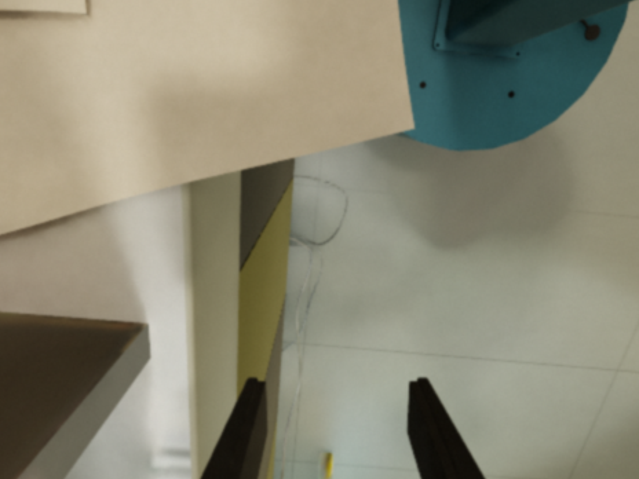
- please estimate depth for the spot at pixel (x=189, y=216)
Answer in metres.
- Its depth is about 0.15 metres.
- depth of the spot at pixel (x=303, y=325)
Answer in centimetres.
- Estimated at 120 centimetres.
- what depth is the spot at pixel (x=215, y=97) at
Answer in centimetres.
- The depth is 13 centimetres.
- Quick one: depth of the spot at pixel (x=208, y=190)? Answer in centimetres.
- About 17 centimetres from the camera.
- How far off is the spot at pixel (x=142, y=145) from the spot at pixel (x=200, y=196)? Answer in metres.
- Roughly 0.03 metres in a straight line.
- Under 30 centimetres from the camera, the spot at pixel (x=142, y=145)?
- Yes
